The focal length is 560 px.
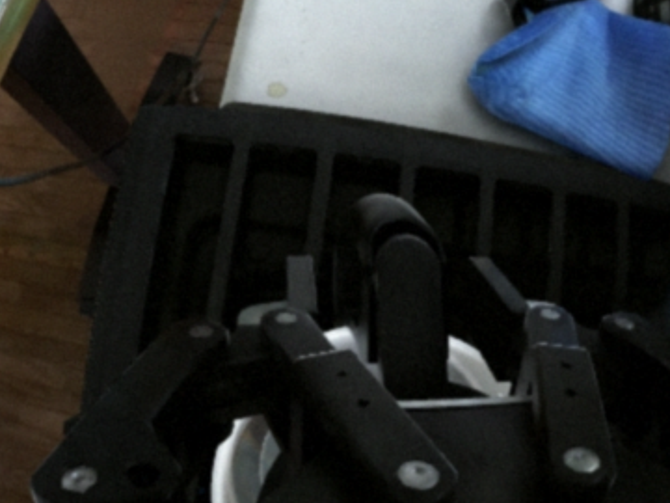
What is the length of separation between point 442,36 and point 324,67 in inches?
3.67

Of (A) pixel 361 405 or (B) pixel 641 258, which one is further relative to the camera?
(B) pixel 641 258

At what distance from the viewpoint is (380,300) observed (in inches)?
7.19

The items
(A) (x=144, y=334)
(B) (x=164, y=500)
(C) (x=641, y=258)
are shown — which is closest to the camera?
(B) (x=164, y=500)

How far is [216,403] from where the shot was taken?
0.390 ft

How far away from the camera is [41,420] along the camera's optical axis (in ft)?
3.878

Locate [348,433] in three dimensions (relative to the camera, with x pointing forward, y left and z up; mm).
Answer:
(81, -2, -27)

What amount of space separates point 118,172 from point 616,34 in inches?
36.12

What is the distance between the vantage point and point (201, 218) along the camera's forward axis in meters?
0.356

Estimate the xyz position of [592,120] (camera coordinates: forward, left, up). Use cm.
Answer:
(38.0, -19.1, 9.5)

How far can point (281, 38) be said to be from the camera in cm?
38.5

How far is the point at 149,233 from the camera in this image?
1.057 feet

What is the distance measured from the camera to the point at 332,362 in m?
0.099

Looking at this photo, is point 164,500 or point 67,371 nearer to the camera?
point 164,500

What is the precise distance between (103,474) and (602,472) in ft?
0.240

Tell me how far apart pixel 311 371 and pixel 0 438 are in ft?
4.634

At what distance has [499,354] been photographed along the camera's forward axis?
142 millimetres
